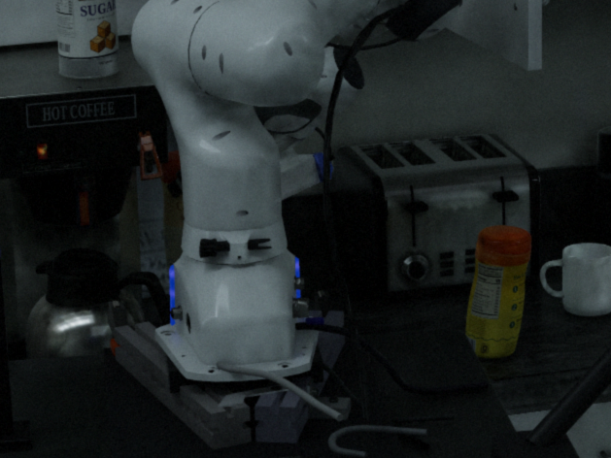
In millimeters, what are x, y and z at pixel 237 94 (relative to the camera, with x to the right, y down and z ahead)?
(-73, -145, 2599)

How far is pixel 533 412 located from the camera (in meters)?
3.320

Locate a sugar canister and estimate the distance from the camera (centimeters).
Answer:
(82, 16), 309.5 centimeters

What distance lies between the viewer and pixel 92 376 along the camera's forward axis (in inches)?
113.16

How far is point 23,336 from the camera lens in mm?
3371

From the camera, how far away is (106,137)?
121.99 inches

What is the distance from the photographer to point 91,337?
3.201 meters

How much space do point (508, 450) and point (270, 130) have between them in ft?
2.784

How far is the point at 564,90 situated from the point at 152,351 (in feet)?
4.255

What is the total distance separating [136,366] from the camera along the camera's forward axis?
2.789 m

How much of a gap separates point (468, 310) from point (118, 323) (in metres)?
0.643

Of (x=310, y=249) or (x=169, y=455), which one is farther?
(x=310, y=249)

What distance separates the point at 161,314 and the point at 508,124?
86.3cm

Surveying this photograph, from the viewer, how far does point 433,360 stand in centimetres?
288.1

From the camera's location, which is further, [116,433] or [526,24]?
[526,24]

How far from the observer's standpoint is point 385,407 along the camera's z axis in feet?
8.818

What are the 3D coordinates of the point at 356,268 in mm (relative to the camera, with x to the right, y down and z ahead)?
(77, 60, 3697)

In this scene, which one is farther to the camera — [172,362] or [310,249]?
[310,249]
